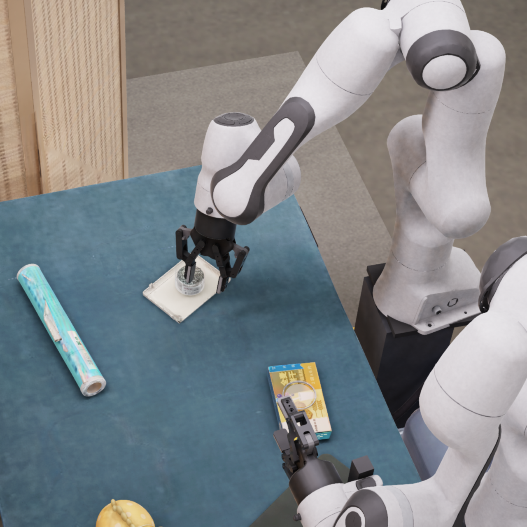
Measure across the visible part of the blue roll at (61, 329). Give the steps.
Real size: about 4.4 cm
Edges: (50, 336), (71, 323)
Size in pixels = sqrt((71 - 50)^2 + (336 - 323)^2) = 25 px
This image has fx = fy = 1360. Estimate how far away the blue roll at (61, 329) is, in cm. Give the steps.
Distance from the camera = focal length * real size / size in pixels = 1360 * 4.4 / 25 = 239.4 cm
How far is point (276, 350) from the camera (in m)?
2.511
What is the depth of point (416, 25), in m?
2.054
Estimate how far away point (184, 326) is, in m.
2.533
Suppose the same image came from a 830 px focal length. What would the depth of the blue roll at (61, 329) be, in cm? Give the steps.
Distance from the camera = focal length * real size / size in pixels = 830 * 4.4 / 25 = 146.1 cm
